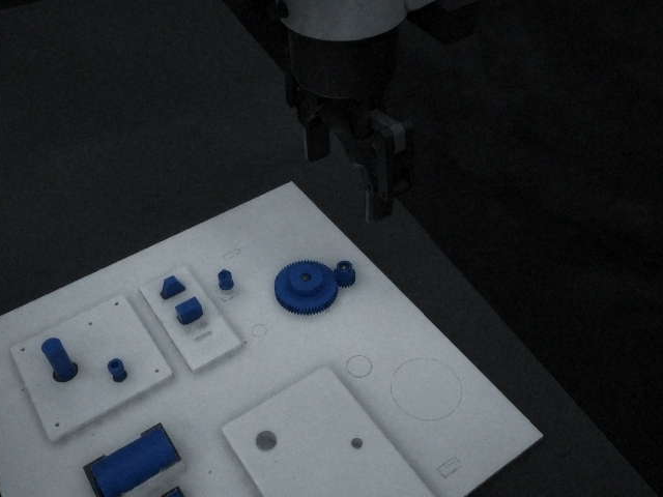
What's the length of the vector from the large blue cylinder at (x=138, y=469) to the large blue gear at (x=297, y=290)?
21.4 cm
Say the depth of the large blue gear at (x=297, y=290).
62.9 cm
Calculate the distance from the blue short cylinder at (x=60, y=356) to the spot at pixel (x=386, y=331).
28.7 cm
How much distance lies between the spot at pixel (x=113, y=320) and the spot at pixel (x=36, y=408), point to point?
10.2 cm
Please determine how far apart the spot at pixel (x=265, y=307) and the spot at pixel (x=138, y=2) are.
66.4 cm
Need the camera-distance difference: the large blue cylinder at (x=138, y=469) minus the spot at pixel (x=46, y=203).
-24.7 cm
